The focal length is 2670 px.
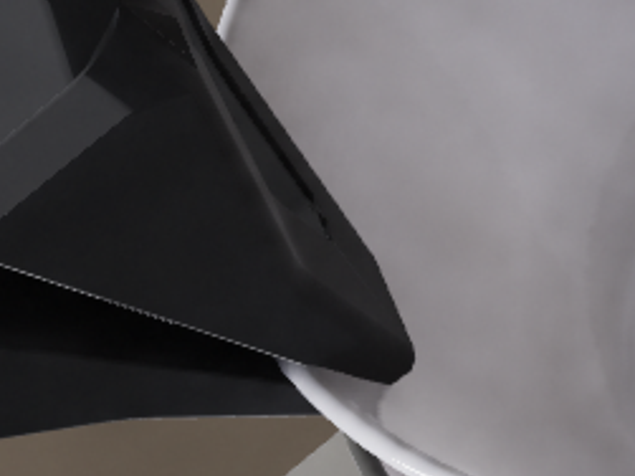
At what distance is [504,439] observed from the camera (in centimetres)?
25.6

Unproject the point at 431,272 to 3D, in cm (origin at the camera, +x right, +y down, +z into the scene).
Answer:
(1.1, 0.3, 26.6)

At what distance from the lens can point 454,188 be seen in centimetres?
27.3

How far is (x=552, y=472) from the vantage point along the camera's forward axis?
25.7 cm

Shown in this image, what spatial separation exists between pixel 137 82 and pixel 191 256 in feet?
0.09

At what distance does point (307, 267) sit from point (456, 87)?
0.07 metres

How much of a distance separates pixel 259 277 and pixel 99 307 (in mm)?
13

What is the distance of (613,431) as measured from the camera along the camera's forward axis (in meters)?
0.27

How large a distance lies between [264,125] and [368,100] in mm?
37

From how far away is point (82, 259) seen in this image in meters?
0.18

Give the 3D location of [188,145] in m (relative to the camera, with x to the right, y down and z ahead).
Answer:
(-0.009, -0.006, 0.177)

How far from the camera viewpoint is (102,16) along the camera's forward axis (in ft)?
0.54

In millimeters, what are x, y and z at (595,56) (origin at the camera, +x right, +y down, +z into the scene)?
(30, -19, 285)

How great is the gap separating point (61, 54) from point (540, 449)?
107 millimetres

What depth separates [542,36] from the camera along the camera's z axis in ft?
0.92

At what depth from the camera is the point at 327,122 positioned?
0.26m

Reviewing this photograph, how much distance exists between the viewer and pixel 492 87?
10.96 inches
